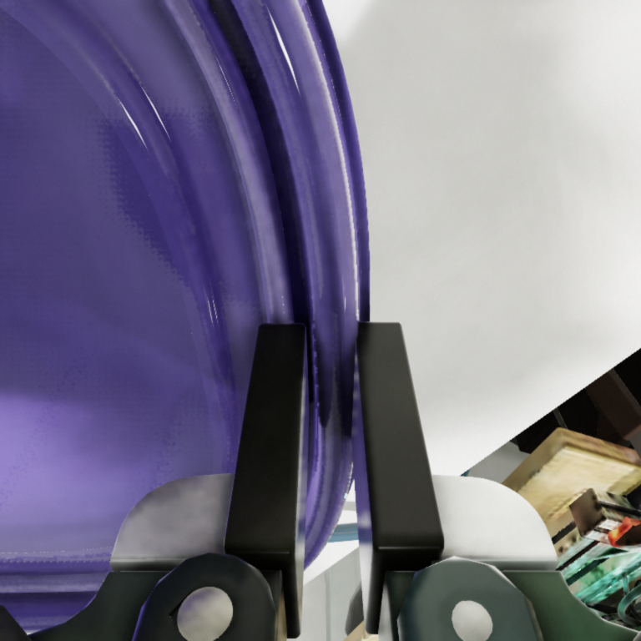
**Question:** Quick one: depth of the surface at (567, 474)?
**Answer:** About 57.1 centimetres

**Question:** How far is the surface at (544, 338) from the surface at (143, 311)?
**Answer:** About 16.9 centimetres

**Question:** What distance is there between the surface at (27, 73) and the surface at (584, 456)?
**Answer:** About 60.1 centimetres

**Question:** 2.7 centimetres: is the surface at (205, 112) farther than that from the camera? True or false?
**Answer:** True

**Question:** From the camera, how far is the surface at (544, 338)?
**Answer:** About 20.8 centimetres

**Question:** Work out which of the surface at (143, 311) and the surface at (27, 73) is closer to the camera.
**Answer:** The surface at (27, 73)

